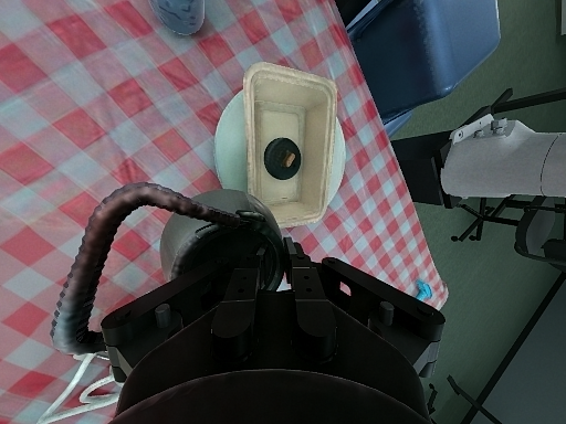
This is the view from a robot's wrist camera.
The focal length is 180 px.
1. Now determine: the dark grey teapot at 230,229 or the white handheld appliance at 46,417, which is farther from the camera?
the white handheld appliance
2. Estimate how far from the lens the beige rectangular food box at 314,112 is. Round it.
26 centimeters
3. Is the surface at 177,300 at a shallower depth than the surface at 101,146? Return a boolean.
true
